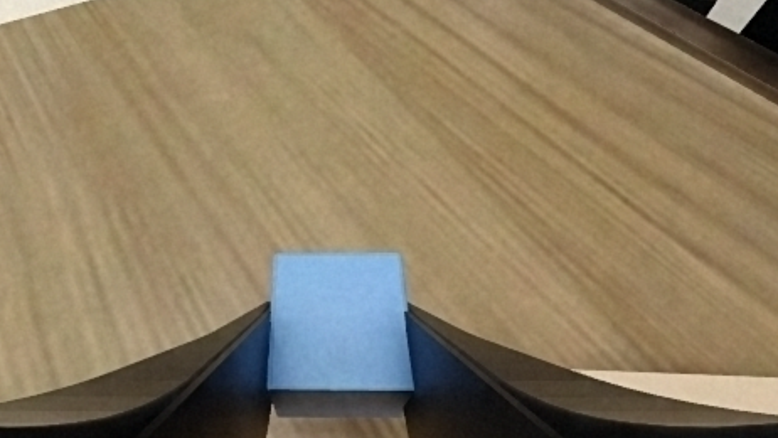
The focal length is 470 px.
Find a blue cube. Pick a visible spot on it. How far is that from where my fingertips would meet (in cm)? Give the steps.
Where the fingertips would meet: pixel (331, 316), depth ≈ 11.5 cm
Blue cube: pixel (349, 342), depth ≈ 9.6 cm
Forward = object depth − fingertip depth = 9.6 − 11.5 = -1.9 cm
Right of the fingertips ≈ 0.4 cm
Down from the fingertips ≈ 0.1 cm
Distance = √(forward² + right² + down²) = √((-1.9)² + 0.4² + 0.1²) = 1.9 cm
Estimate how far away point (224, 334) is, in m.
0.07
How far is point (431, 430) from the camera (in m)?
0.08
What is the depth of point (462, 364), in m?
0.06
